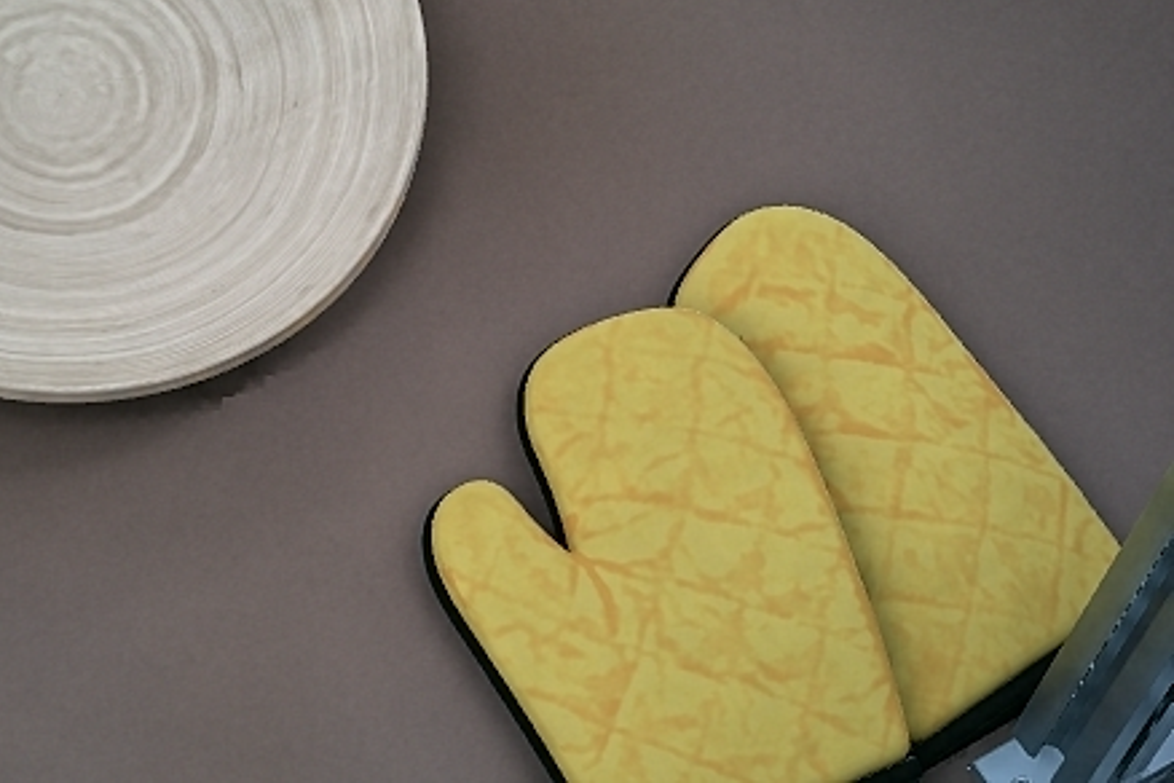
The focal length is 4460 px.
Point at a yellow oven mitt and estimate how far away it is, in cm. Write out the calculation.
Pixel: (623, 671)
Edges: (474, 658), (838, 521)
Size in the image = sqrt((838 - 474)^2 + (658 - 521)^2) = 389 px
Physical size: about 15.1 cm
Distance = focal length * physical size / size in the image = 4460 * 15.1 / 389 = 173.1 cm
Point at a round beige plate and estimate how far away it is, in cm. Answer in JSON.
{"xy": [229, 36], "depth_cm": 184.1}
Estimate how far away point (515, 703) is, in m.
1.722
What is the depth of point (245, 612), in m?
1.744
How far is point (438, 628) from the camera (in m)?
1.746
